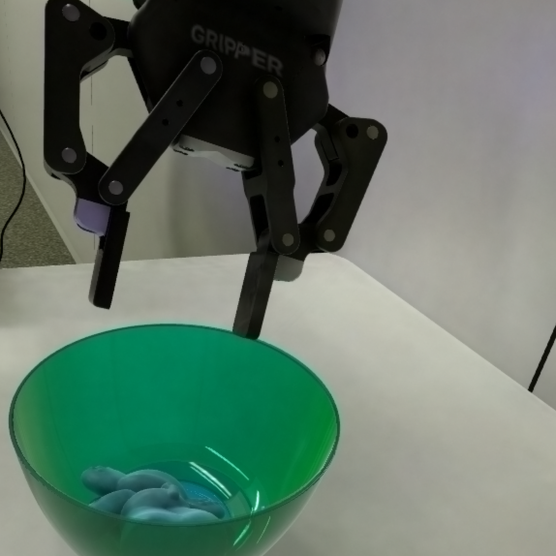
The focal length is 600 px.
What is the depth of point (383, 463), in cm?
39.9
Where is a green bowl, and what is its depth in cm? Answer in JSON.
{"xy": [183, 384], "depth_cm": 35.7}
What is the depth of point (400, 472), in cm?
39.4
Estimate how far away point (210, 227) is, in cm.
105.1
